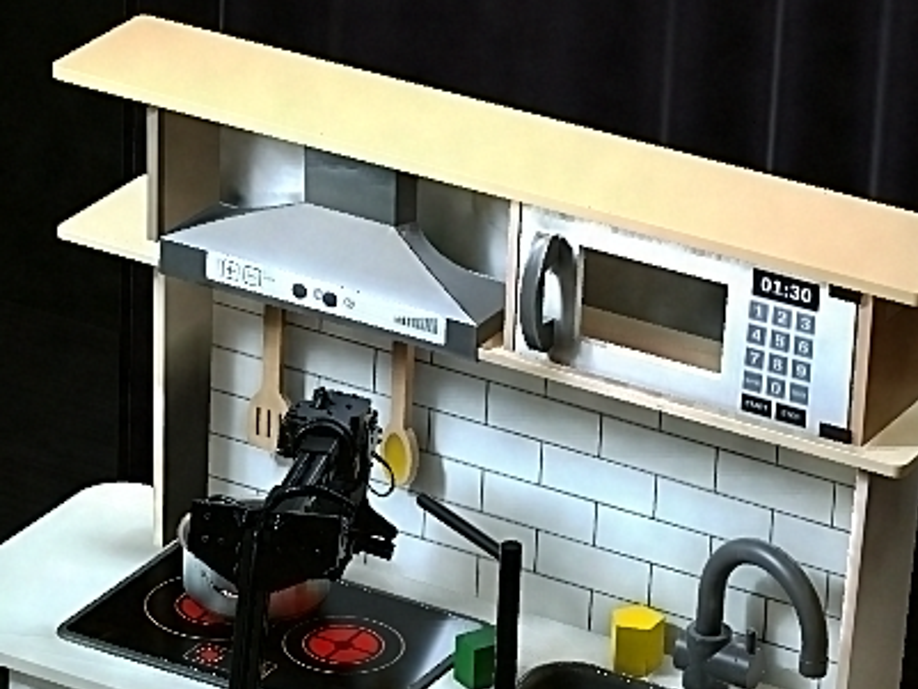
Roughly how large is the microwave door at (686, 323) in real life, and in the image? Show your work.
True span ≈ 25.5 cm
Edges: (519, 279), (853, 367)
Span in the image = √((853 − 519)² + (367 − 279)²) = 345 px
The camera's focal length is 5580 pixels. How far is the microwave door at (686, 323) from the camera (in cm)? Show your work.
Depth = focal length × true span / span in the image = 5580 × 25.5 / 345 = 412.4 cm
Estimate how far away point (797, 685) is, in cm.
418.6
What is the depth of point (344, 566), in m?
4.212
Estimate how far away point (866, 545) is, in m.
4.033
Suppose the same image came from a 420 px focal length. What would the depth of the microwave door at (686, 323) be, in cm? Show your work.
Depth = focal length × true span / span in the image = 420 × 25.5 / 345 = 31.0 cm
